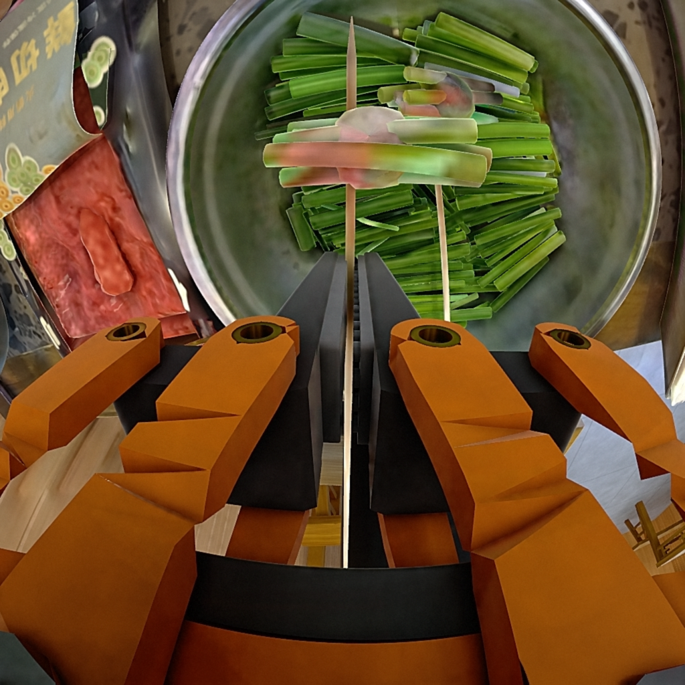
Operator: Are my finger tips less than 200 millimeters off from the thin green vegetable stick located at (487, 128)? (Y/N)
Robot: Y
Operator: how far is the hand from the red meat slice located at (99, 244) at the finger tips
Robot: 154 millimeters
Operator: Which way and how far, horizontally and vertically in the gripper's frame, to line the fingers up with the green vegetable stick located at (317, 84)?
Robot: left by 14 millimeters, up by 76 millimeters
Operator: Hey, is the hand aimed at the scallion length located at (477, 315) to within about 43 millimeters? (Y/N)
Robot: N
